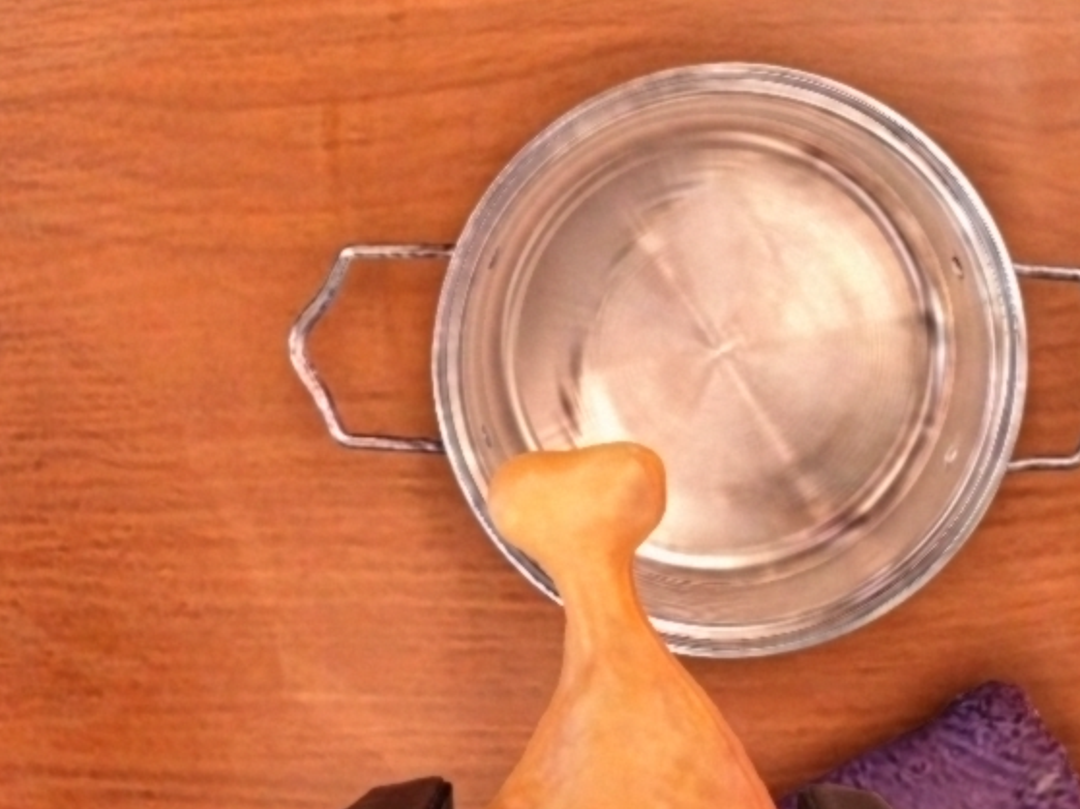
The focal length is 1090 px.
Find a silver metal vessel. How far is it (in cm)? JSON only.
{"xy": [659, 300], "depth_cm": 20.6}
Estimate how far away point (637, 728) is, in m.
0.13
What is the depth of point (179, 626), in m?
0.21
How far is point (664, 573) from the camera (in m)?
0.20
